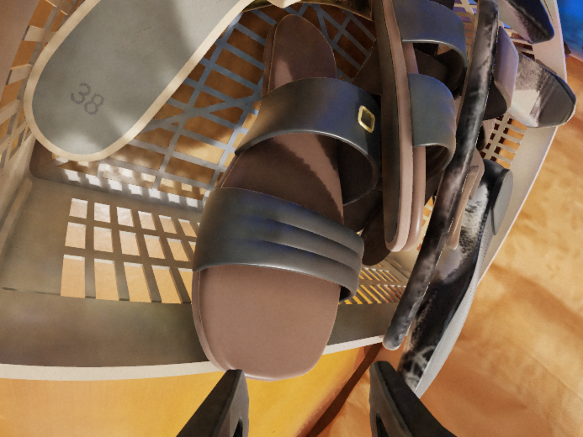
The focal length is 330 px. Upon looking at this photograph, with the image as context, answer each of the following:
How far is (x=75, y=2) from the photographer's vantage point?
10.2 cm

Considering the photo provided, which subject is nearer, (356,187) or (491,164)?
(356,187)

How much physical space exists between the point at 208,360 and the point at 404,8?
0.637 feet

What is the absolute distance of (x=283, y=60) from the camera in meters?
0.173

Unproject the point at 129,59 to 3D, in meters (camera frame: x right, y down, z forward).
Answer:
(-0.061, -0.060, 0.103)

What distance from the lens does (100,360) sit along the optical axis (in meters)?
0.096

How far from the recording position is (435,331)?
8.33 inches

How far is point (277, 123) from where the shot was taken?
0.438 ft

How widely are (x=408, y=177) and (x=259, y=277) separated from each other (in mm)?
74

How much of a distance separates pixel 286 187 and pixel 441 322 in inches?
6.05

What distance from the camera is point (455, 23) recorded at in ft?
0.466

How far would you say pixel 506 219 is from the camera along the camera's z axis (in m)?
0.322

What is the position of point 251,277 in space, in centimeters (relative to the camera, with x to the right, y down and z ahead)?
(-1.6, 2.4, 13.0)

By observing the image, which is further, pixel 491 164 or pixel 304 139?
pixel 491 164

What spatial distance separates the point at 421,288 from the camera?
0.175 m

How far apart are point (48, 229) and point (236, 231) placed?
0.104 metres

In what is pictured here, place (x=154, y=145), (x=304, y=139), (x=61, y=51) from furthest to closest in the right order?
(x=154, y=145) → (x=304, y=139) → (x=61, y=51)

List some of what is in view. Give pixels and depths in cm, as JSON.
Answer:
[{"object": "shoe", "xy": [443, 223], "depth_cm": 16.7}, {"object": "white plastic basket", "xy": [23, 199], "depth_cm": 13.2}, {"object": "brown sandal", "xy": [412, 131], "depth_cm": 12.5}]
